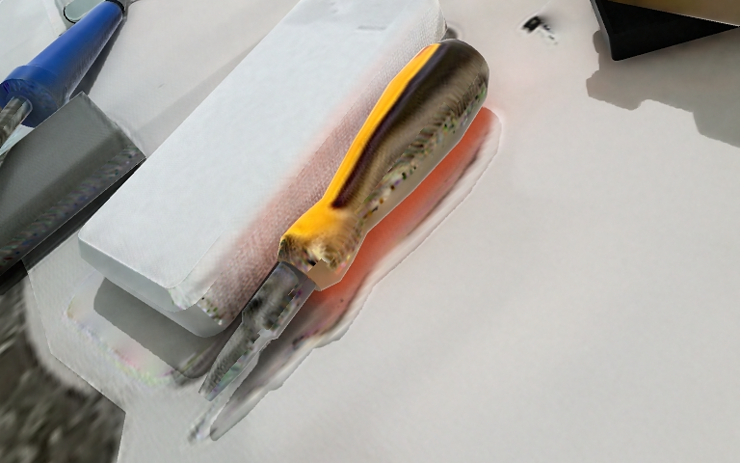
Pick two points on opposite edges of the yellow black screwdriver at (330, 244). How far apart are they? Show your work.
Actual size ≈ 10.1 cm
Edge pixels: (242, 372), (471, 45)
Size in the image = √((471 - 242)² + (372 - 45)²) = 399 px
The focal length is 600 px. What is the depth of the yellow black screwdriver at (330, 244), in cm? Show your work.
Depth = focal length · actual size / size in the image = 600 · 10.1 / 399 = 15.2 cm
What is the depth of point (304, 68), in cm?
19.5
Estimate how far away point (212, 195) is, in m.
0.171
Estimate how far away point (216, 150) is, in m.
0.185
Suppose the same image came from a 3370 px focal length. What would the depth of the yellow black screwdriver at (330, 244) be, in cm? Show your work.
Depth = focal length · actual size / size in the image = 3370 · 10.1 / 399 = 85.3 cm
